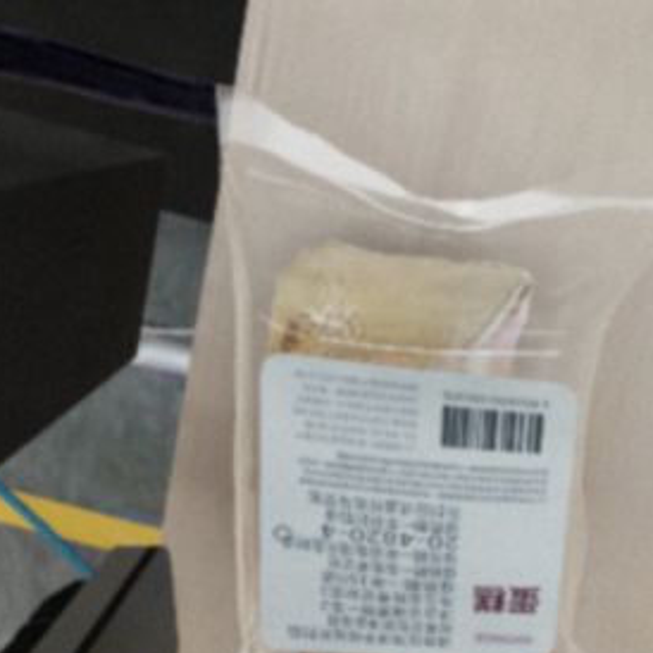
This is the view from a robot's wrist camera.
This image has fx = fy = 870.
**Tell me the horizontal and vertical moves to align the end effector with the spot at <513, 582>. Tell me briefly.**
It needs 13 mm right and 28 mm down.

**is it lined up with the bread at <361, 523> within 42 mm or not**
yes

**does the tool need to go right to center on the spot at <320, 508>**
no

**Estimate the camera's range to the spot at <320, 508>. Tell me briefly.**
Depth: 187 mm.

**How much approach distance remains between the fingertips and the bread? Tell me briefly.**
48 mm along the approach axis.

**If the end effector travels 30 mm straight along where it's pointed, does it stop short of the spot at <513, 582>?**
yes

